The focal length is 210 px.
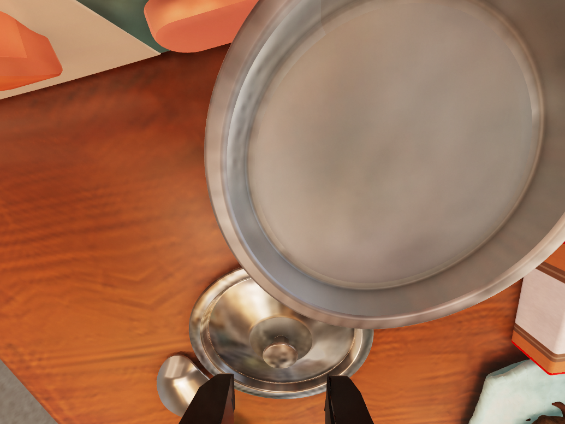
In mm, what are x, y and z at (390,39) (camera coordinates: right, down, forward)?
(17, -28, 33)

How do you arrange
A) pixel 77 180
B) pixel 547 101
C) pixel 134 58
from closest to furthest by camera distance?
pixel 547 101, pixel 134 58, pixel 77 180

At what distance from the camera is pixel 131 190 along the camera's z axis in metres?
0.097

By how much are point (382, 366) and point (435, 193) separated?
13.5cm

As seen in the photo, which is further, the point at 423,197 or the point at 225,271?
the point at 225,271

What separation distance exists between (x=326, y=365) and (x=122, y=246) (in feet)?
0.425

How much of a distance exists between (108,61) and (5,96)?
1.73 inches

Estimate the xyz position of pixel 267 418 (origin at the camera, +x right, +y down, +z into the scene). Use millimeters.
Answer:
(-9, 144, 152)

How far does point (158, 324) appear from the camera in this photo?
12.5 cm

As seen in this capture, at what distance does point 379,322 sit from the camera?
0.149ft

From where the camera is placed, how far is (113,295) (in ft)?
0.390

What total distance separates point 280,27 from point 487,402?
20.4cm

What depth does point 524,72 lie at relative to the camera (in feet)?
0.108

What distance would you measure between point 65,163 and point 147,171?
34mm

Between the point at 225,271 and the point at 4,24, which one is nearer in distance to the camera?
the point at 4,24

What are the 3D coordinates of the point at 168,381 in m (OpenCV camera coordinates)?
(-0.063, 0.095, 0.126)

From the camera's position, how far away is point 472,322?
0.372 feet

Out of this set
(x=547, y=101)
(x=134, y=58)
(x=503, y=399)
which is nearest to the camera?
(x=547, y=101)

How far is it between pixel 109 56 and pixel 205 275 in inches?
3.61

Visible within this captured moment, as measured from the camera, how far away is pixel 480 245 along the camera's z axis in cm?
4.5

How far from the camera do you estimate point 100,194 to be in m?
0.099

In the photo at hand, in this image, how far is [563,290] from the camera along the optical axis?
0.085 m

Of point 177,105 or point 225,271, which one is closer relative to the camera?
point 177,105
